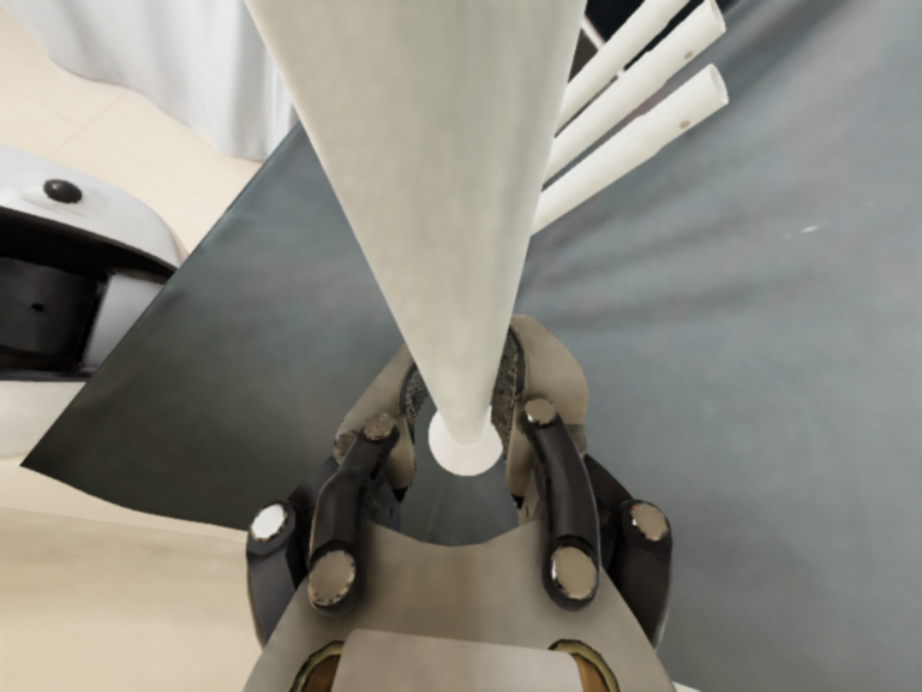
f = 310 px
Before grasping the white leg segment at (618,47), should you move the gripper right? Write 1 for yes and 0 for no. 1
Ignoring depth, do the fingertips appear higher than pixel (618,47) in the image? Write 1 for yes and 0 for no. 0
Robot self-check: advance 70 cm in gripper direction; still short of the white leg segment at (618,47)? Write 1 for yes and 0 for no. 0
